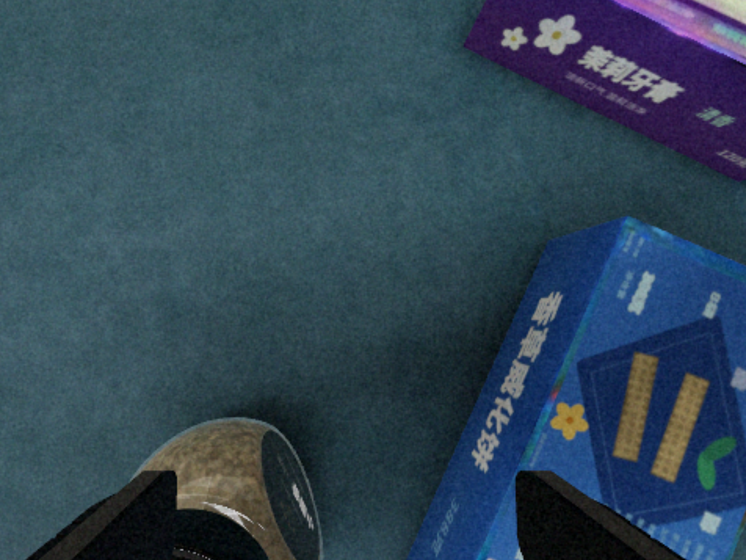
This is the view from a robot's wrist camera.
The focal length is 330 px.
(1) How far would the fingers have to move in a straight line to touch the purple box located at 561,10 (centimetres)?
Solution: 23.8 cm
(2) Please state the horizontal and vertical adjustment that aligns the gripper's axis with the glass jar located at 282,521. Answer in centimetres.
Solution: 2.3 cm left / 3.6 cm down
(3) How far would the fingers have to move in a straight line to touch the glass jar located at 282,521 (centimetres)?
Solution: 6.4 cm
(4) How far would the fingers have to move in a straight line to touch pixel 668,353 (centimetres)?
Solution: 15.8 cm
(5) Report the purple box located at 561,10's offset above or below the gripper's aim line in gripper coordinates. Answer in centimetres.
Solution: 20.0 cm up
